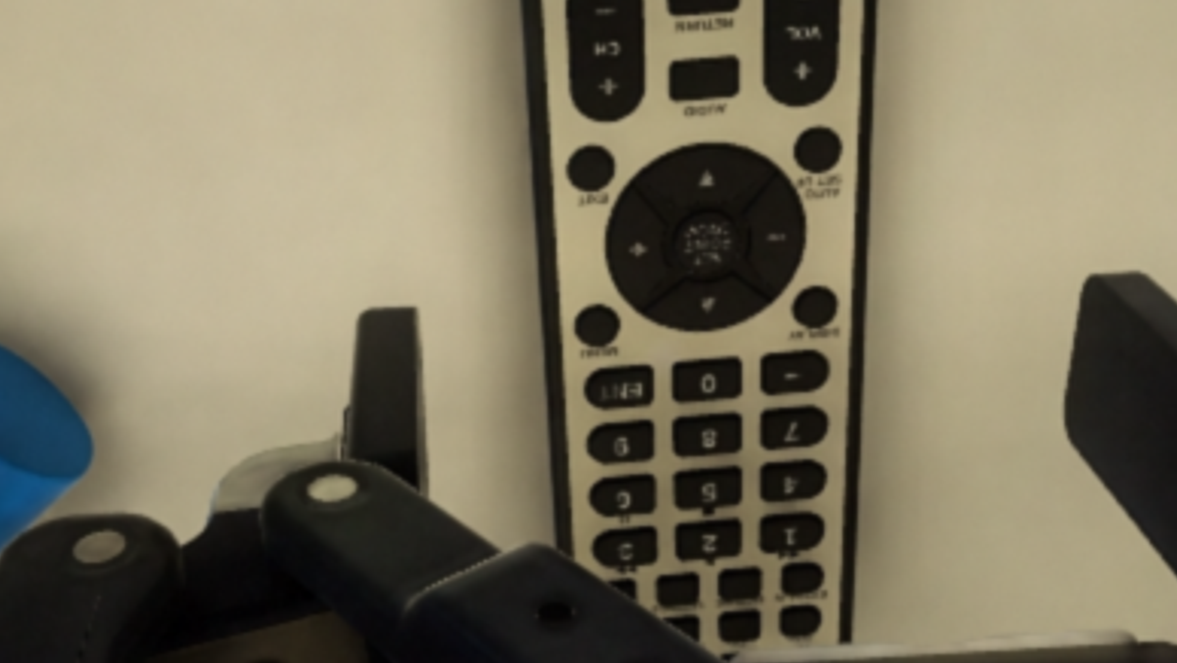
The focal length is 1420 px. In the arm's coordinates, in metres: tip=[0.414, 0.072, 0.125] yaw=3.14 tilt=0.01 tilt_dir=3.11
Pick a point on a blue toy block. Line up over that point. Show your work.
Blue toy block: pixel (10, 427)
Spot straight below the gripper: (687, 223)
Gap right in the image ≈ -0.103 m
Gap up in the image ≈ -0.029 m
Image right, in the arm's axes = (cos(yaw), sin(yaw)) = (cos(3.14), sin(3.14)) = (-1.000, 0.002)
Image up, in the arm's axes = (-sin(yaw), cos(yaw)) = (-0.002, -1.000)
Move = gap right × image right + gap up × image up = -0.103 × (-1.000, 0.002) + (-0.029) × (-0.002, -1.000) = (0.103, 0.029) m
Target = tip + move = (0.414, 0.072) + (0.103, 0.029) = (0.517, 0.101) m
Distance to move = √(0.103² + 0.029²) = 0.107 m
Already lined up (within 0.02 m)? 0.107 ≥ 0.02, so no
